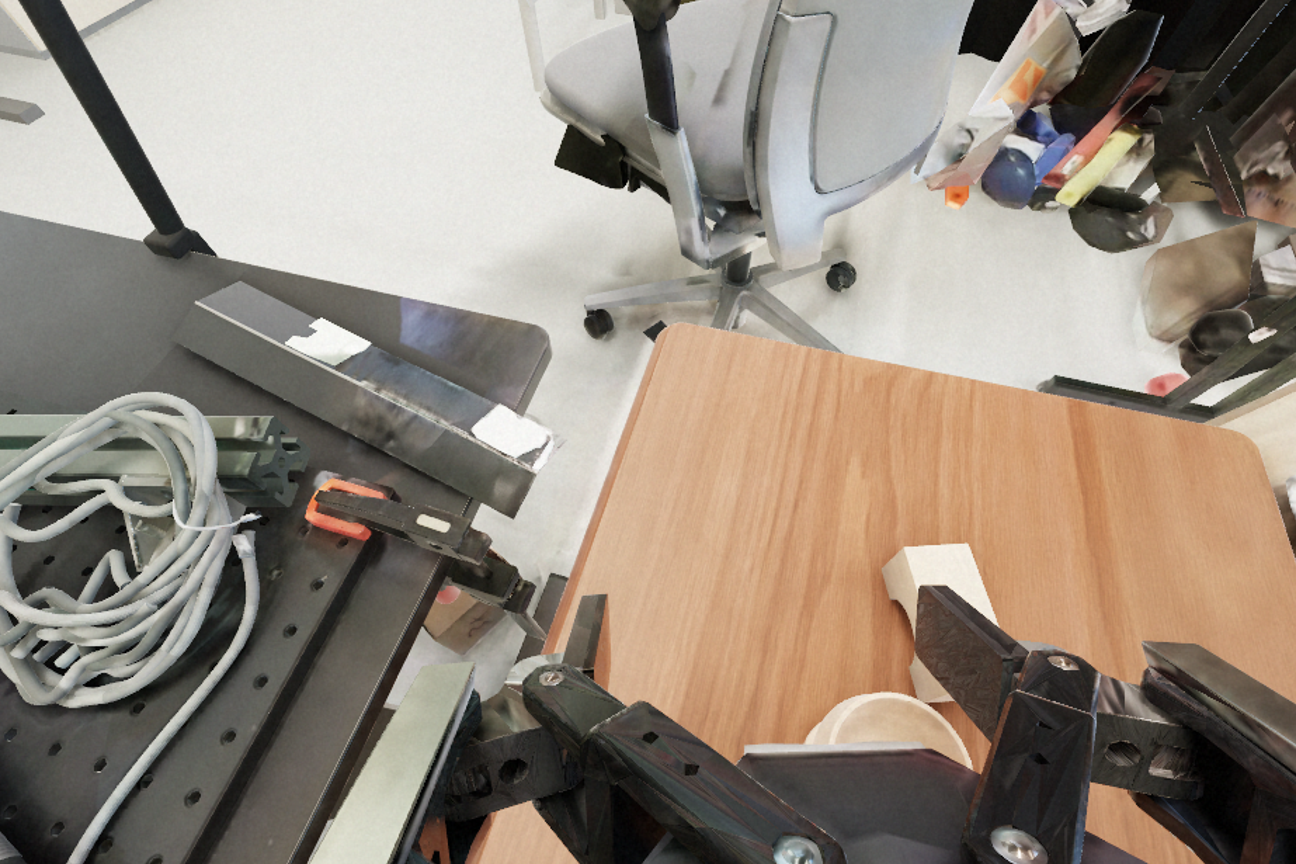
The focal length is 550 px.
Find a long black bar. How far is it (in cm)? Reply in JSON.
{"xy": [264, 335], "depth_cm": 37.9}
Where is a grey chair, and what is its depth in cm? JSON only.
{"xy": [812, 104], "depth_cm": 62.9}
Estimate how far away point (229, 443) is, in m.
0.308
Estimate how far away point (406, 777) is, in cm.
7.7
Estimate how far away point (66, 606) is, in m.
0.262
